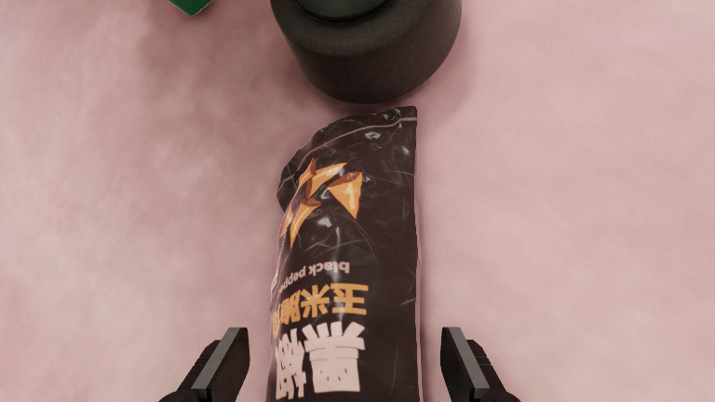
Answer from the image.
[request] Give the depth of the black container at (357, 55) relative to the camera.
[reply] Close to 15.0 centimetres.
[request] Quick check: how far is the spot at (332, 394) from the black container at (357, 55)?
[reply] It's about 15.1 centimetres.
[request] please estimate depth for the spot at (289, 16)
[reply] I'd estimate 15.7 centimetres.
